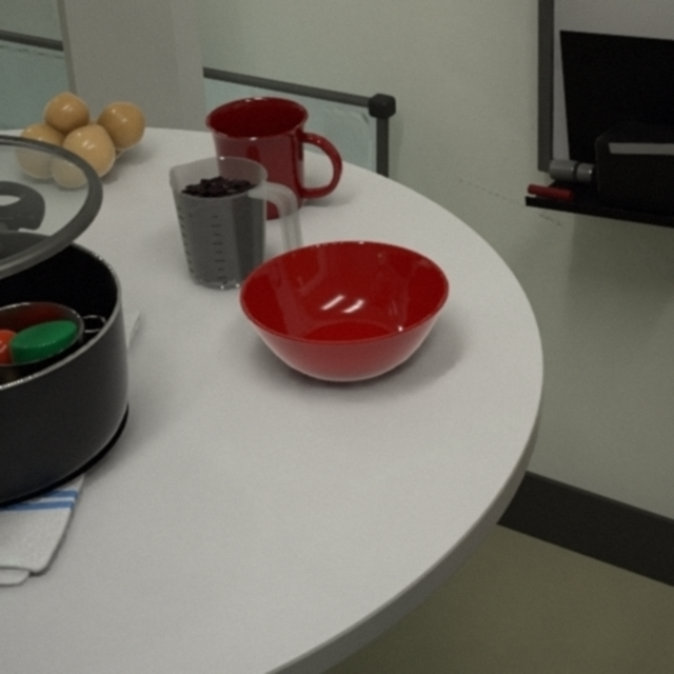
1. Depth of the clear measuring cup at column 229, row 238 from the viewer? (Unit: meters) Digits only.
1.46
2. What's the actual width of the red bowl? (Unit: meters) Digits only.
0.15
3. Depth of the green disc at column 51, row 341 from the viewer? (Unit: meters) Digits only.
1.26
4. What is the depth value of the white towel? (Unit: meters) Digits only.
1.19
